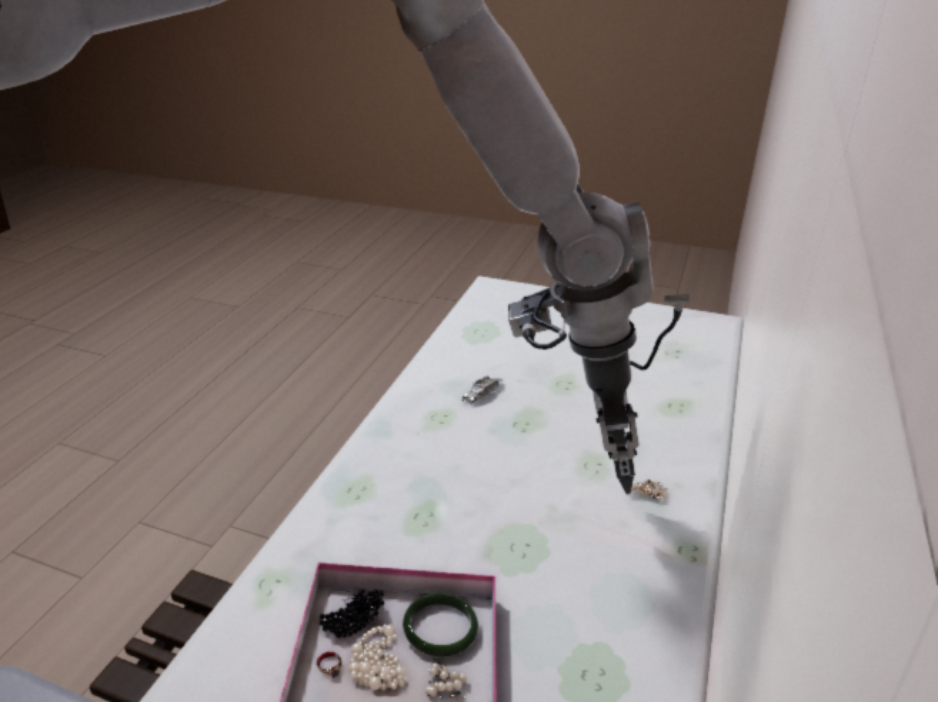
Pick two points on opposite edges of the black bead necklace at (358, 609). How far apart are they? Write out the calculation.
Real size: about 6.6 cm
Edge pixels: (329, 630), (383, 592)
Apparent size = sqrt((383 - 329)^2 + (630 - 592)^2) = 66 px
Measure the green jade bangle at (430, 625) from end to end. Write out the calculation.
Real size: about 7.5 cm
Edge pixels: (402, 625), (477, 625)
Apparent size = 477 - 402 = 75 px
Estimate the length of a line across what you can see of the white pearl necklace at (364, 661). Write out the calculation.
Real size: about 4.7 cm
Edge pixels: (348, 666), (394, 654)
Apparent size = sqrt((394 - 348)^2 + (666 - 654)^2) = 48 px
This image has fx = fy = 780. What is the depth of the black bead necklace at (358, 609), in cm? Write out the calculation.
Depth = focal length * real size / apparent size = 780 * 6.6 / 66 = 78.0 cm
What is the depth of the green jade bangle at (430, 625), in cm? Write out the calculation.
Depth = focal length * real size / apparent size = 780 * 7.5 / 75 = 78.0 cm
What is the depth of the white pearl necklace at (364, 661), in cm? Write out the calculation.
Depth = focal length * real size / apparent size = 780 * 4.7 / 48 = 76.4 cm
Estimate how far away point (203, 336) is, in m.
2.436
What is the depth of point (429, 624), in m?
0.804
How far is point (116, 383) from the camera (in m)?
2.207
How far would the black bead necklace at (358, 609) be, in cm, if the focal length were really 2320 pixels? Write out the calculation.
Depth = focal length * real size / apparent size = 2320 * 6.6 / 66 = 232.0 cm
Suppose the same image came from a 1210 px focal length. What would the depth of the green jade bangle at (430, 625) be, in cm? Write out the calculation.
Depth = focal length * real size / apparent size = 1210 * 7.5 / 75 = 121.0 cm
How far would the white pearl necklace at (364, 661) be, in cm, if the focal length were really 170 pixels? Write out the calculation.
Depth = focal length * real size / apparent size = 170 * 4.7 / 48 = 16.6 cm
